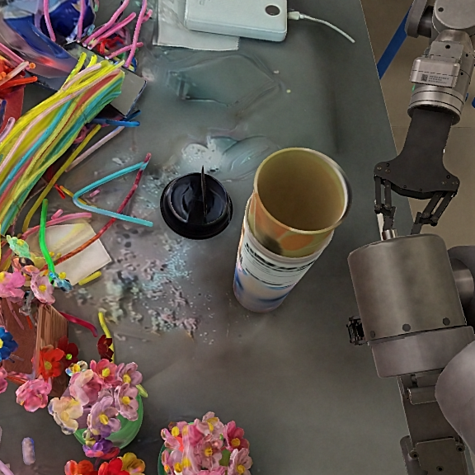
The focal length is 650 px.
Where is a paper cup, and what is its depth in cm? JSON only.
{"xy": [313, 208], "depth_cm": 62.5}
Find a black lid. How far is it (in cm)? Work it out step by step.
Pixel: (192, 210)
Edge pixels: (180, 176), (211, 238)
Size in the image = sqrt((211 - 180)**2 + (238 - 176)**2) = 69 px
True size ~ 8.5 cm
Depth = focal length * true size / size in the image = 650 * 8.5 / 69 = 80.1 cm
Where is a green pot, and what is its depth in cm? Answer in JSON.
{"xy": [117, 399], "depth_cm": 57.5}
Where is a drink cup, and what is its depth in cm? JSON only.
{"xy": [263, 294], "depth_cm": 68.3}
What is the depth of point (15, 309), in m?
0.674
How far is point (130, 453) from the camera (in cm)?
56.8
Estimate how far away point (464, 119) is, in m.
1.819
